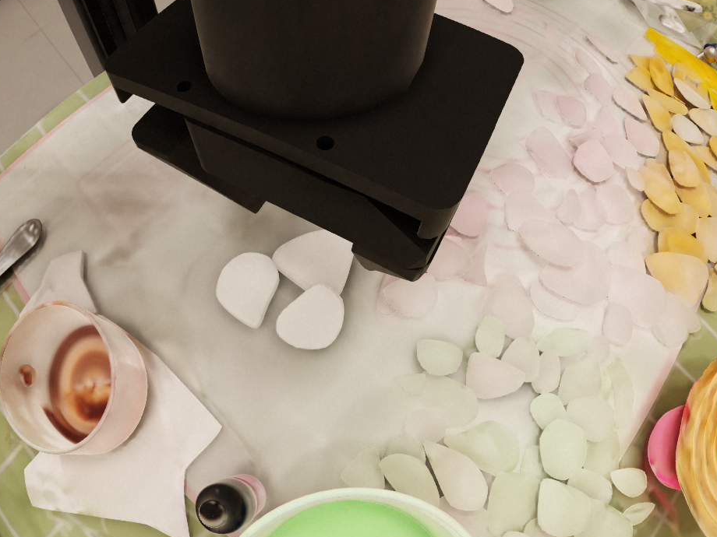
measured depth of the small pot near (48, 397) - 18 cm
nearer of point (706, 261) and the green petal near (571, 510) - the green petal near (571, 510)
measured distance the small pot near (48, 397) to point (706, 261) - 40 cm
depth at point (499, 104) - 10 cm
point (615, 275) depth from viewpoint - 24 cm
